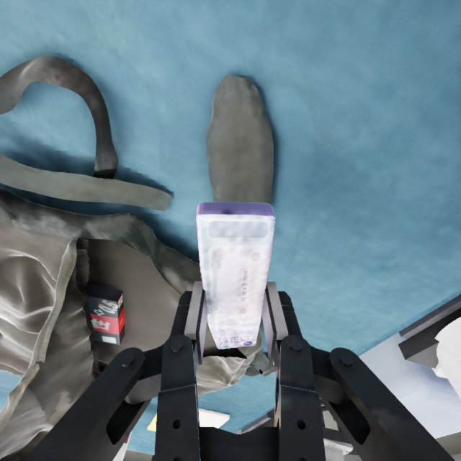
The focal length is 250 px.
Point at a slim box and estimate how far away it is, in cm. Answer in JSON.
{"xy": [236, 294], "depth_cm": 13.5}
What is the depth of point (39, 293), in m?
0.238
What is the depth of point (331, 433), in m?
0.529
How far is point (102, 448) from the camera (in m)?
0.083
